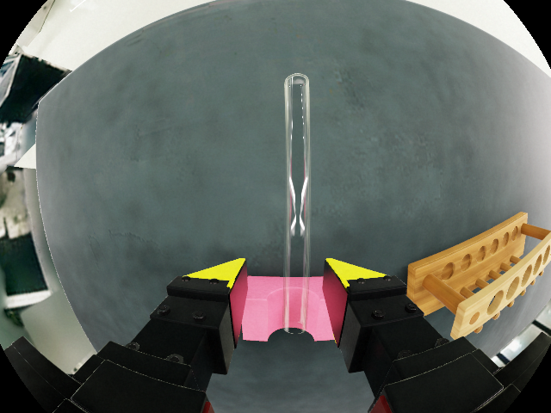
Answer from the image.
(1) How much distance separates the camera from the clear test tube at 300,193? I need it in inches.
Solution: It's about 5.4 in away.
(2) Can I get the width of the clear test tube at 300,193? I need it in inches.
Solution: Roughly 0.7 in.
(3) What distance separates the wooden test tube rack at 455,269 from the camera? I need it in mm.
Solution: About 159 mm.
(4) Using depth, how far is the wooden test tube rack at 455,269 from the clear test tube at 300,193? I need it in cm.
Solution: Somewhere around 19.1 cm.
